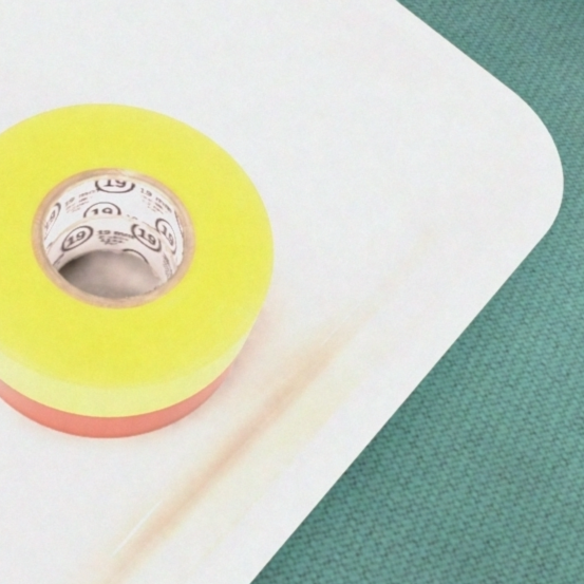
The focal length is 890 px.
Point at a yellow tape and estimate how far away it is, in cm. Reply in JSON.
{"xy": [61, 168], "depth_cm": 20.8}
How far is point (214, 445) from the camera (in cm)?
22.7
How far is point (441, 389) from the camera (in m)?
0.250
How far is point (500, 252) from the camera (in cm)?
22.0
